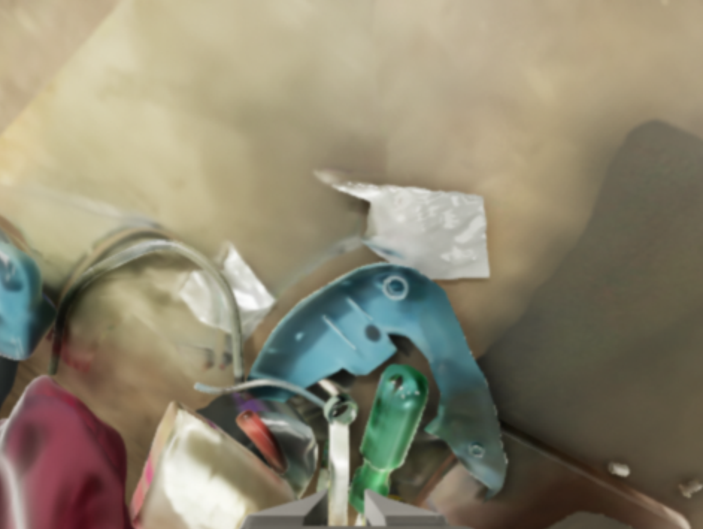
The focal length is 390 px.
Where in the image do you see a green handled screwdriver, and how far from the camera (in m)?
(379, 450), 0.202 m

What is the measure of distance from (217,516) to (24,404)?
0.116m

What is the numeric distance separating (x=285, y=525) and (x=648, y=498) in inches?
8.35

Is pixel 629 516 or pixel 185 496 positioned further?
pixel 629 516

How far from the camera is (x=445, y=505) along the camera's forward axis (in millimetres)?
227

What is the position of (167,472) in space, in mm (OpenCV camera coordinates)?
(-81, 93, 164)

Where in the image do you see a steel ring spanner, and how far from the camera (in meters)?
(338, 459), 0.212 meters

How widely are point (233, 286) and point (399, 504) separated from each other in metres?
0.143

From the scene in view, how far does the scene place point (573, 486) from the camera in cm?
20.3

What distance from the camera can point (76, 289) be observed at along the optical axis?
24.6 cm

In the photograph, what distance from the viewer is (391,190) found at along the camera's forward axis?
0.183 meters

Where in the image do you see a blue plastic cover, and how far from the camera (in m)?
(397, 304), 0.202 m

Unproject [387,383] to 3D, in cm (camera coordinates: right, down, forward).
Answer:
(1.8, 6.1, 19.3)

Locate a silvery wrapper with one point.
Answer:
[421, 241]

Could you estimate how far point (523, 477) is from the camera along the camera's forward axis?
0.209 m

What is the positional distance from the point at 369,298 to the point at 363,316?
0.011 meters

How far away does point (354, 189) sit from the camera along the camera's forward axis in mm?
185

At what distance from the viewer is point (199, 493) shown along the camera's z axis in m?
0.168

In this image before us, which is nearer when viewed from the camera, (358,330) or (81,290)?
(358,330)

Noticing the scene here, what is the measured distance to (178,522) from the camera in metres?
0.165

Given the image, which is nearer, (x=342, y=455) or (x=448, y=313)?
(x=448, y=313)
